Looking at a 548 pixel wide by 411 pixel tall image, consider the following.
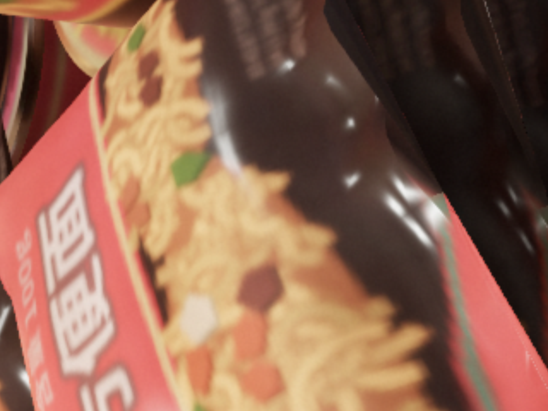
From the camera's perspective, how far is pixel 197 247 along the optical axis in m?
0.188

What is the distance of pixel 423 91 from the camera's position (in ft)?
0.706

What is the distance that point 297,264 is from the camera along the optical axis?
174 millimetres

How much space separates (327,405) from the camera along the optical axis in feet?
0.531

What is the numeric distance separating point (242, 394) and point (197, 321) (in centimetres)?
1.9

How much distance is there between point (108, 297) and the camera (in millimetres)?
206

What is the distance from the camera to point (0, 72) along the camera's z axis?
13.94 inches

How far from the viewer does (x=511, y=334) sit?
0.158 m

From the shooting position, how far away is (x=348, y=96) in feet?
0.616

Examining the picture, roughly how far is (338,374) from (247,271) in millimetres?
28

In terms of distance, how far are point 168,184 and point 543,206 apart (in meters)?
0.078

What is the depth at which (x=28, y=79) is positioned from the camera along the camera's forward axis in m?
0.345

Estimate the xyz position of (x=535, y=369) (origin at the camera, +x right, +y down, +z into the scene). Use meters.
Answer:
(0.044, 0.027, 0.154)

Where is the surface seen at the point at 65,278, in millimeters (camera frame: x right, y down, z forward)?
(-49, 17, 223)

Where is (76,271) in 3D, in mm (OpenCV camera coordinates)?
(-46, 15, 221)
